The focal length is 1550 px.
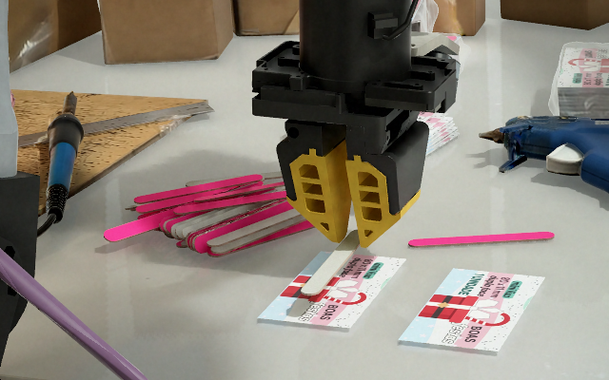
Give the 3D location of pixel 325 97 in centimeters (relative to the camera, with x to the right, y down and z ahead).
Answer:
(1.1, -4.6, 76.9)

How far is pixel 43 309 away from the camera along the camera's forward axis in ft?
1.693

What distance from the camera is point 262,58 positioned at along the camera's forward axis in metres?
0.805

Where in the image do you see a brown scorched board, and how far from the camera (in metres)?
[113, 149], 1.044 metres

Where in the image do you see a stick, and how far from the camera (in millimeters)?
(315, 283), 779 millimeters

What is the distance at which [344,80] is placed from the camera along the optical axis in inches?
30.19

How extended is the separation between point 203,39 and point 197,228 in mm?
396

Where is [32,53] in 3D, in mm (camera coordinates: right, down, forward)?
(-224, -112, 1277)

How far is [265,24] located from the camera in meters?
1.317

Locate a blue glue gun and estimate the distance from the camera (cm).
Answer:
[587,159], 92.1 cm

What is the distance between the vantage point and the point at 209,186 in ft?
3.098

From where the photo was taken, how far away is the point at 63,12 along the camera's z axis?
130.2 cm

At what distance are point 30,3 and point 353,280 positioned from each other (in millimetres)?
541

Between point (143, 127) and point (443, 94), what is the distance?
1.204 ft

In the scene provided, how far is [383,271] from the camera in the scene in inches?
32.57

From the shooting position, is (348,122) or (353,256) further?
(353,256)

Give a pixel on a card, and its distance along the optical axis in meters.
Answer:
(477, 296), 0.789 meters

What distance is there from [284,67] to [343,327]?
0.140 meters

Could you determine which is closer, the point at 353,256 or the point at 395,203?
the point at 395,203

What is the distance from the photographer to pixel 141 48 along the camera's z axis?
1257mm

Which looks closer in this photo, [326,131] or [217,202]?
[326,131]
